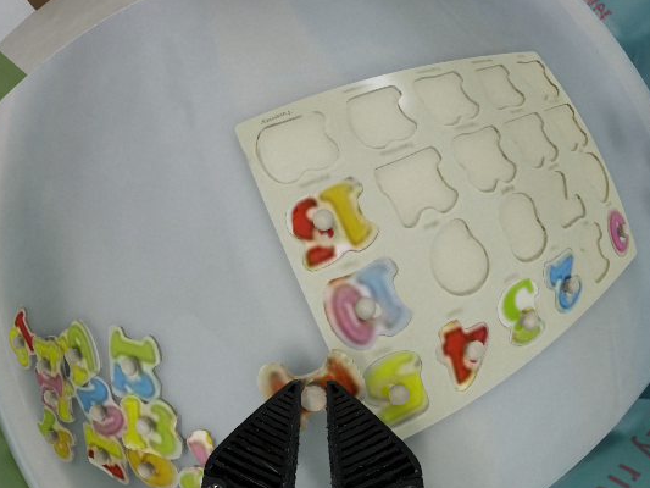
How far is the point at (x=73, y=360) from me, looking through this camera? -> 13.9 cm
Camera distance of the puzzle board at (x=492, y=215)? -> 17.0 cm
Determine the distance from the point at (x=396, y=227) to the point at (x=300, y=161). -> 6.9 cm
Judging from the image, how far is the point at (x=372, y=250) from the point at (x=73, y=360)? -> 21.1 cm
